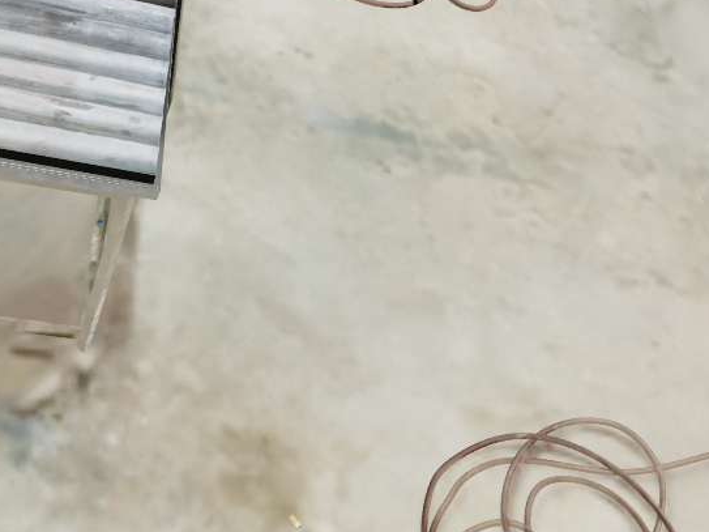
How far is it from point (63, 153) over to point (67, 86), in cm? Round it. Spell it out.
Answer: Fourteen centimetres.
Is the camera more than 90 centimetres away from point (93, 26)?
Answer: Yes.
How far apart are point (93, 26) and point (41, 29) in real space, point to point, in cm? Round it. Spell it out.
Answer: Nine centimetres.
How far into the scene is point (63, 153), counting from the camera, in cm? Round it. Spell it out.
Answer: One hundred eighty-nine centimetres.
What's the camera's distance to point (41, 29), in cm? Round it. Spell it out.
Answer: One hundred ninety-nine centimetres.
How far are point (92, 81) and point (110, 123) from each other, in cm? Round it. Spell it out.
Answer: Nine centimetres.
